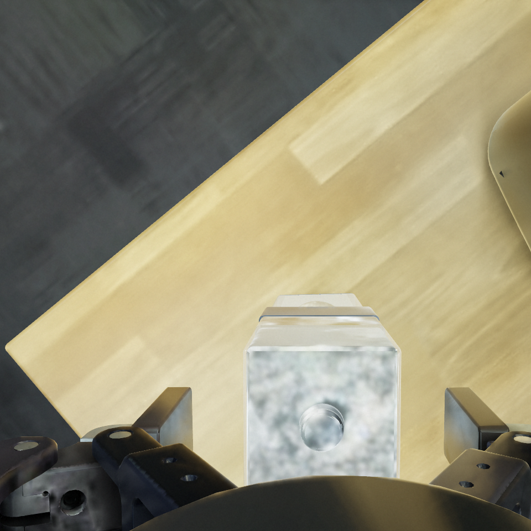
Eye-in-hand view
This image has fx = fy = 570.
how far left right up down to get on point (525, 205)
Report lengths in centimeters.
10.1 cm to the right; 7.1 cm up

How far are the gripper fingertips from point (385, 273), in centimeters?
14.4 cm

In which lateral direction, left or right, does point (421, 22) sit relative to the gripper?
right

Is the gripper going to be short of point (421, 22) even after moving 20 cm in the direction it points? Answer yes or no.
no

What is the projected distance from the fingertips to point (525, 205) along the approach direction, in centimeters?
9.5 cm

